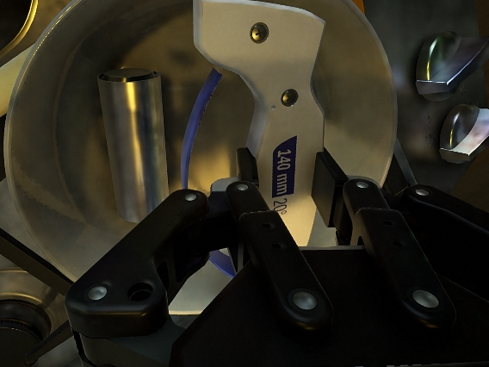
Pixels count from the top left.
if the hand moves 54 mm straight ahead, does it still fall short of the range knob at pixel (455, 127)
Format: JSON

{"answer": true}

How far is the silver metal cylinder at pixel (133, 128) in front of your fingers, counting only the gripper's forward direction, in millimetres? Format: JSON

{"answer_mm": 11}

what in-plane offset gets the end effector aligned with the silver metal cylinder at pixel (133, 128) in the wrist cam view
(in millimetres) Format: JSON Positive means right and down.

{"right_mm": -71, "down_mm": -15}

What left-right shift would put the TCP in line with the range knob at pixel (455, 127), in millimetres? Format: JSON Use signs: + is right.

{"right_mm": 168}

